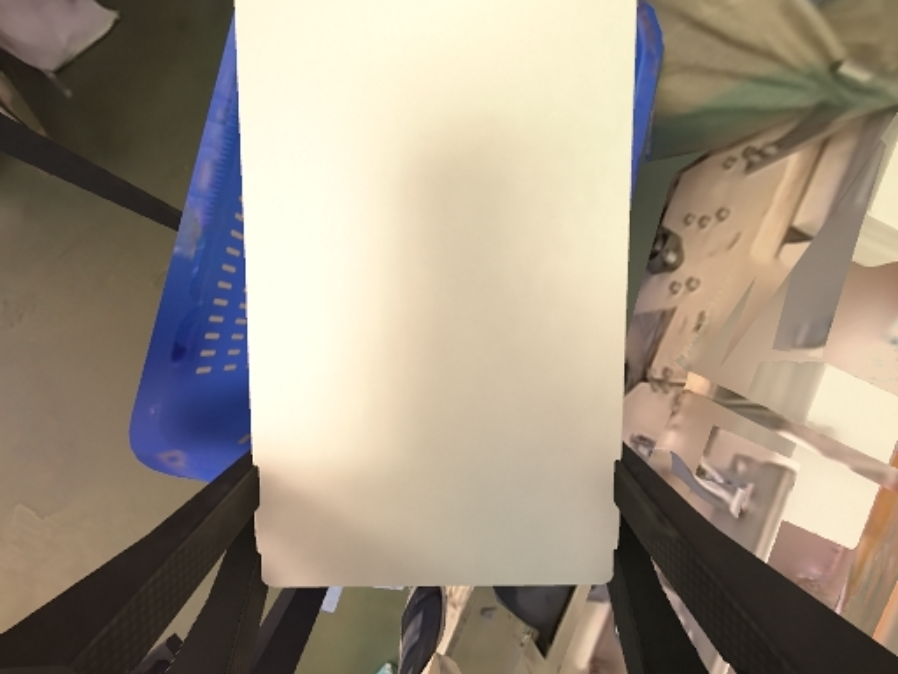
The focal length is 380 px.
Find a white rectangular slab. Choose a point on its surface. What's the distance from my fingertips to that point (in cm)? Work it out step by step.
Where the fingertips would meet: pixel (438, 447), depth ≈ 10.3 cm
White rectangular slab: pixel (407, 423), depth ≈ 8.5 cm
Forward = object depth - fingertip depth = 8.5 - 10.3 = -1.8 cm
Right of the fingertips ≈ -0.7 cm
Down from the fingertips ≈ -1.0 cm
Straight-line distance = √(forward² + right² + down²) = √((-1.8)² + (-0.7)² + (-1.0)²) = 2.2 cm
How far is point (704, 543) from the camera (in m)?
0.064
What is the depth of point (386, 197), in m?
0.082
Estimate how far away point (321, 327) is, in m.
0.084
